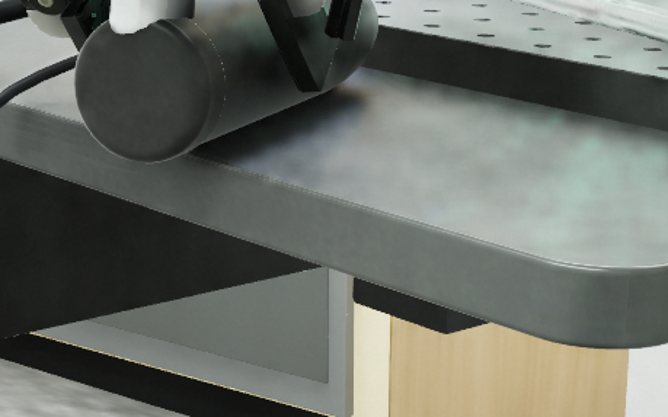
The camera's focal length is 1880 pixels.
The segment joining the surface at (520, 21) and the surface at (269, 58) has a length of 6.5 inches.
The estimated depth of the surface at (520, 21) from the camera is 26.3 inches.
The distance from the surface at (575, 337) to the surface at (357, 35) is 7.5 inches.
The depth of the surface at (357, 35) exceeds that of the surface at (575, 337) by 6.5 inches.
